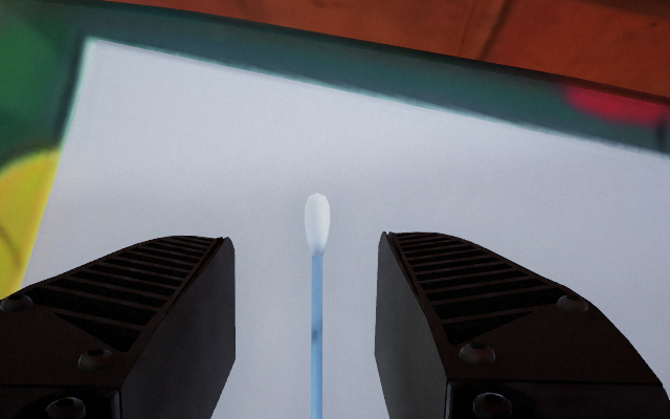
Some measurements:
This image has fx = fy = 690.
How far from the tips of my gripper is point (53, 213)? Measure in mm.
Answer: 65 mm
What's the planar correction from the current tool axis to the blue cotton swab? Measure in mm.
Answer: right 2 mm, up 8 mm
Determine the left-right offset of point (61, 171) from the fingertips. Measure in mm.
Answer: left 57 mm
Gripper-to-point (343, 110) alignment offset, please. Measure in mm.
Answer: right 8 mm, up 30 mm
Still short of point (343, 110) after the jaws advance 15 mm straight ahead? Return a boolean.
Answer: true
From the fingertips, how far forward (along the gripper axis) is the blue cotton swab? Measure in mm.
Answer: 20 mm
